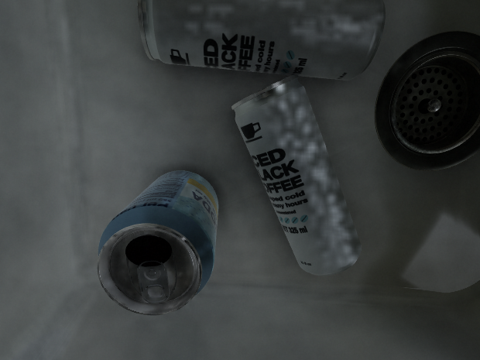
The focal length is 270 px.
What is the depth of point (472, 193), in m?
0.26
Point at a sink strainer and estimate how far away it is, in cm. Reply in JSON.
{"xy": [446, 81], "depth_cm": 25.7}
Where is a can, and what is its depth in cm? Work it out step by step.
Pixel: (314, 217)
Opposite edges: (263, 89), (343, 270)
Size in pixels = sqrt((343 - 263)**2 + (270 - 89)**2) = 198 px
Physical size ~ 15.1 cm
Distance = focal length * physical size / size in pixels = 270 * 15.1 / 198 = 20.6 cm
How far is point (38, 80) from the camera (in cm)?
19.5
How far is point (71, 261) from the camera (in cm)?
25.3
